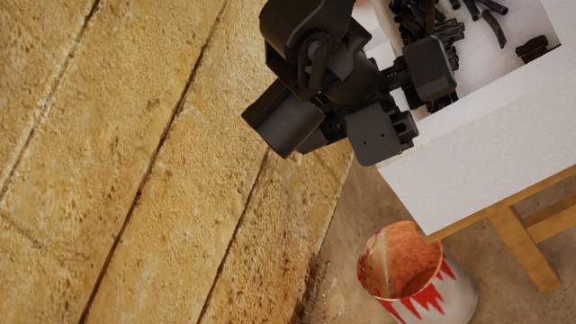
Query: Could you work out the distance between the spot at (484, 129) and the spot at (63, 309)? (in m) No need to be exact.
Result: 0.6 metres
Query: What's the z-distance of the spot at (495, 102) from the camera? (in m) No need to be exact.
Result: 1.5 metres
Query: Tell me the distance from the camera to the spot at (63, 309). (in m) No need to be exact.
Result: 1.7 metres
